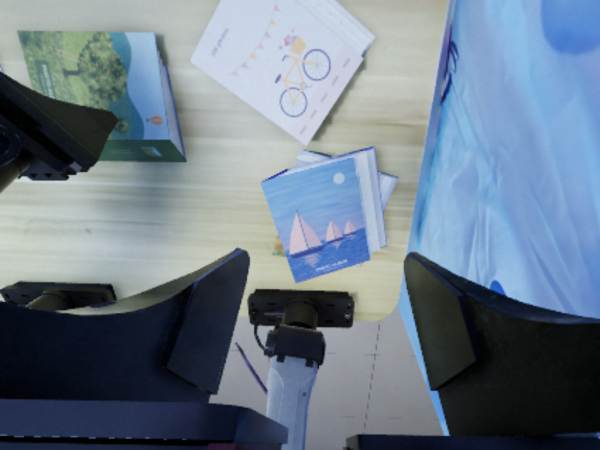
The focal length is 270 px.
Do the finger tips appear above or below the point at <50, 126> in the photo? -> In the photo, the finger tips are below the point at <50, 126>.
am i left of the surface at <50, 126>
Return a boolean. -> false
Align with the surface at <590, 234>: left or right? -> Right for the surface at <590, 234>.
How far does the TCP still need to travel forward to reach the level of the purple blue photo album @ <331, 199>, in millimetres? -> 196 mm more.
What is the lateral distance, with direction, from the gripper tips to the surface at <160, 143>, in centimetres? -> 24.0 cm left or so.
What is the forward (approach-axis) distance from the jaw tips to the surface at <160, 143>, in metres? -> Close to 0.254 m.
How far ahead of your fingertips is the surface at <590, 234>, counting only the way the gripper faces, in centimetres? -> 1.9 cm along the approach axis.
